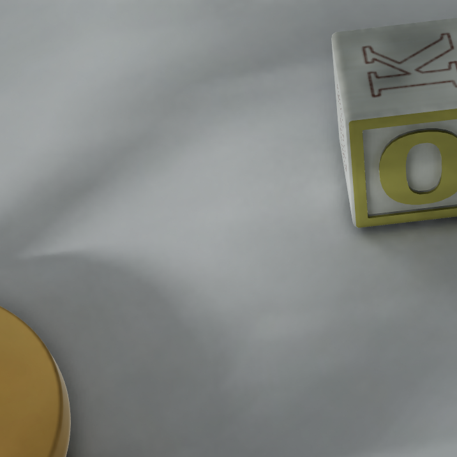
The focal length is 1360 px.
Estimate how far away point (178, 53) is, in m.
0.34
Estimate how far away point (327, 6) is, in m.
0.35
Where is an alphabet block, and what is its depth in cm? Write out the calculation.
Location: (415, 101)
Edge pixels: (407, 23), (430, 219)
Size in the image = √((430 − 407)² + (219 − 23)²) = 197 px
Physical size ≈ 4.1 cm
Distance = focal length × physical size / size in the image = 1360 × 4.1 / 197 = 28.3 cm
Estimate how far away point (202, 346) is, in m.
0.27
